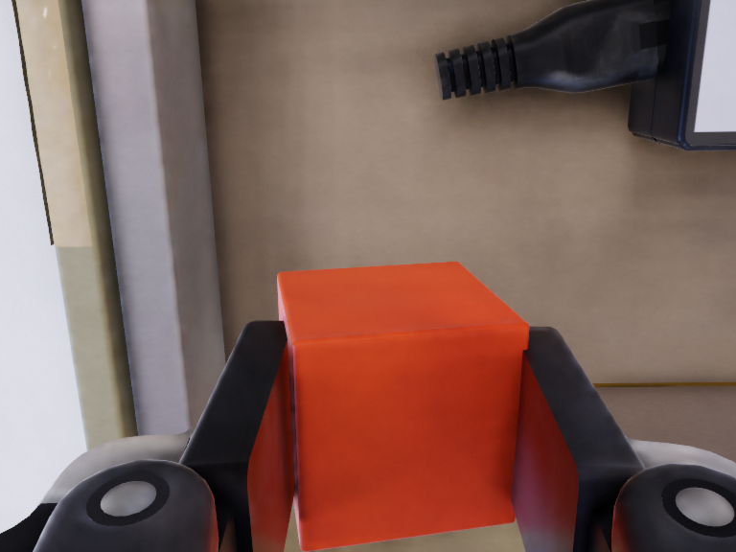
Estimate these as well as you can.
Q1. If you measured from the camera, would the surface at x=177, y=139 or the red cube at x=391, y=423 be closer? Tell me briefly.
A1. Looks like the red cube at x=391, y=423.

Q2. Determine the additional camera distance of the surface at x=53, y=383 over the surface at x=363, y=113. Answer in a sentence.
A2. It's 1.0 in farther away.

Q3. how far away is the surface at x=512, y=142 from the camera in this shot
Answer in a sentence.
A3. It's about 6.5 in away.

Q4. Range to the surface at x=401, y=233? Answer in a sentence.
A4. That's 6.7 in.

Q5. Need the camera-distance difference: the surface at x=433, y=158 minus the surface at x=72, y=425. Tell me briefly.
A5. Close to -1.0 in.

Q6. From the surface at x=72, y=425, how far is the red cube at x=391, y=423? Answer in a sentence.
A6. The distance is about 5.5 in.

